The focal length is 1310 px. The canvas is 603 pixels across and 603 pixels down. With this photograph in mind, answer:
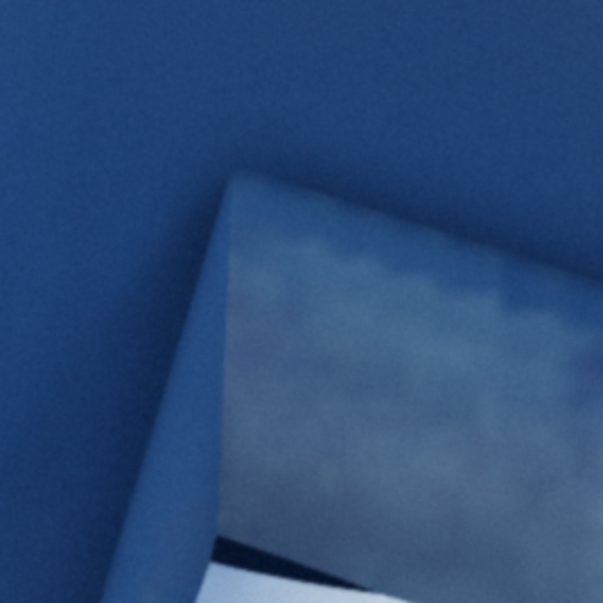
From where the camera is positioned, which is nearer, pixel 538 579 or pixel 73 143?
pixel 538 579

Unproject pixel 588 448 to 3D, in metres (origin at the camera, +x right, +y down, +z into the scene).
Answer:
(0.006, 0.003, 0.027)

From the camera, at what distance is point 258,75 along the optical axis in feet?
0.16

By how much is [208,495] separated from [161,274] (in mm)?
29

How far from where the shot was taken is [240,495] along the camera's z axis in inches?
0.76

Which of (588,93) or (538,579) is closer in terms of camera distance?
(538,579)

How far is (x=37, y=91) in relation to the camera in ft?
0.16

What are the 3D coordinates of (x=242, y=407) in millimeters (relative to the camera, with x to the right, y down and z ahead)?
(-1, 2, 23)

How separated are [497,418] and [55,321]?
1.01 inches

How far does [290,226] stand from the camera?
1.59 inches

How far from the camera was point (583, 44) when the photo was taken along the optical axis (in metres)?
0.05

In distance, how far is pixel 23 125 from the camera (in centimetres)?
4.8

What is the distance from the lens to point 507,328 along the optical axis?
0.119 feet

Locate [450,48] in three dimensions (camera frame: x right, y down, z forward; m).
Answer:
(0.005, -0.009, 0.048)

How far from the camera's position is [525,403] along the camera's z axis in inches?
1.15

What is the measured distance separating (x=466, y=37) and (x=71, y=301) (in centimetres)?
1.7

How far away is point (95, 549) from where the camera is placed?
0.166 ft
